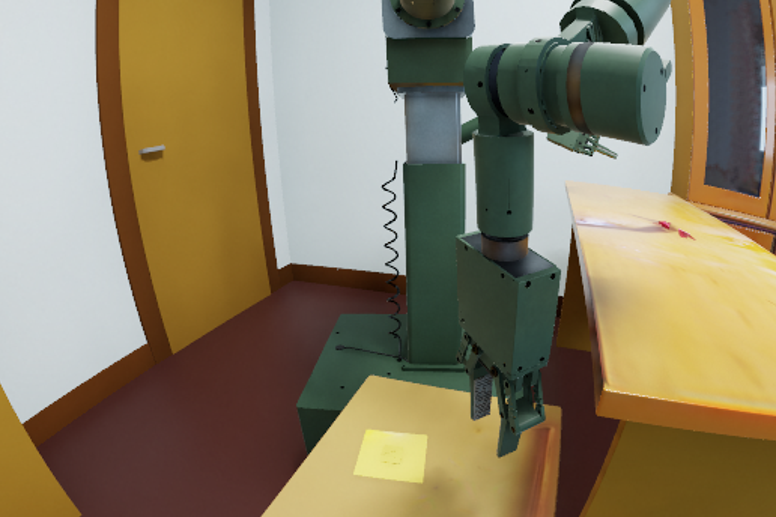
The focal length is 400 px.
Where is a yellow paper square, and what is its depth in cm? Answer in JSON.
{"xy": [367, 468], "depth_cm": 54.7}
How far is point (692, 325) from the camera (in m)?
0.319
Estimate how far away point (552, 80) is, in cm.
17.2
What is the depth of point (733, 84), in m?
0.928
